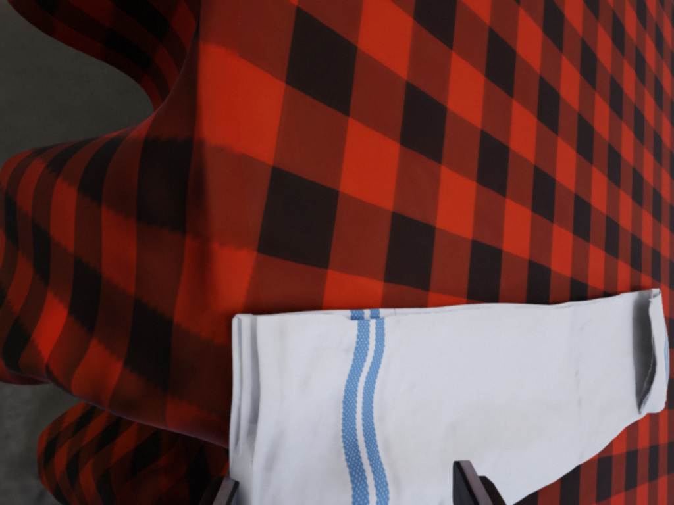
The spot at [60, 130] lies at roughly 794 mm from the camera.
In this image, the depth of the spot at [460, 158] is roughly 300 mm.
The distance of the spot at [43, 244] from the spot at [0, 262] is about 120 mm.
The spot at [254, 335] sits 179 mm from the camera.
